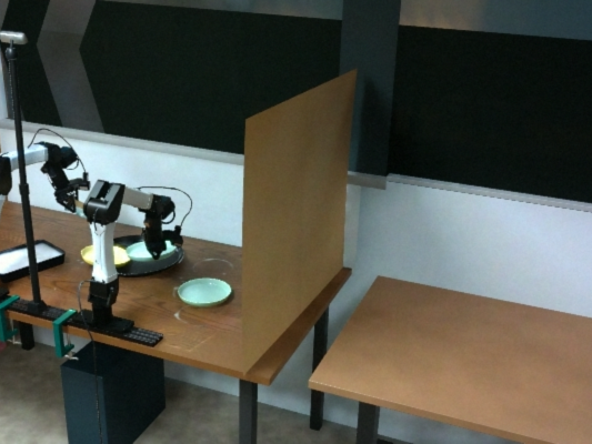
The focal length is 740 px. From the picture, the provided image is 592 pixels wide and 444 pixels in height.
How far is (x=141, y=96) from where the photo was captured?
296.4 centimetres

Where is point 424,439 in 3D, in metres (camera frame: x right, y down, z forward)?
(0.525, 0.885, 3.004)

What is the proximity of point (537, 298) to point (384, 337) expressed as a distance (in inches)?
24.62

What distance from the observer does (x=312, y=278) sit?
256.0 centimetres

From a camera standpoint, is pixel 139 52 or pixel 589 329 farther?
pixel 139 52

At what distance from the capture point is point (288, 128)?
212.2cm

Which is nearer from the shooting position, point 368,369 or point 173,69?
point 368,369

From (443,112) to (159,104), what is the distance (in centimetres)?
113.6

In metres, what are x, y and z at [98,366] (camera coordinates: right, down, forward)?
(-0.734, 0.538, 2.735)

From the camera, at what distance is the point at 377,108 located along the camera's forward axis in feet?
8.580

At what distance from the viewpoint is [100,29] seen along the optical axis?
2.926 m

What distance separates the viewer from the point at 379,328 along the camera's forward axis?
2437mm

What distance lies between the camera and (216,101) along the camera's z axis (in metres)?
2.849

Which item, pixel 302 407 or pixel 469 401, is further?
pixel 302 407

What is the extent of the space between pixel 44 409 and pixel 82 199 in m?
0.917

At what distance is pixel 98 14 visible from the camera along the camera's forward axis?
9.537 feet

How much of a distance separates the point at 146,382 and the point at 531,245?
1592 mm
